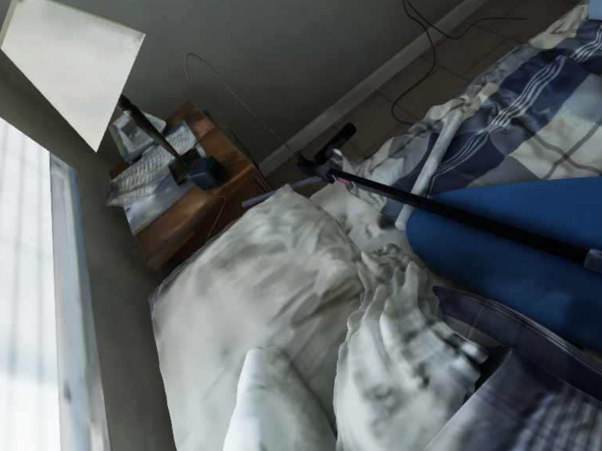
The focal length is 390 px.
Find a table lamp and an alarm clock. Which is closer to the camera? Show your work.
Table lamp: pixel (72, 69), depth ≈ 86.1 cm
Alarm clock: pixel (210, 170), depth ≈ 109.7 cm
Compare the depths: 86.1 < 109.7
Closer to the camera: table lamp
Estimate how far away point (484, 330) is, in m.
0.451
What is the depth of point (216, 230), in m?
1.235
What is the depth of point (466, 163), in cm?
76.8
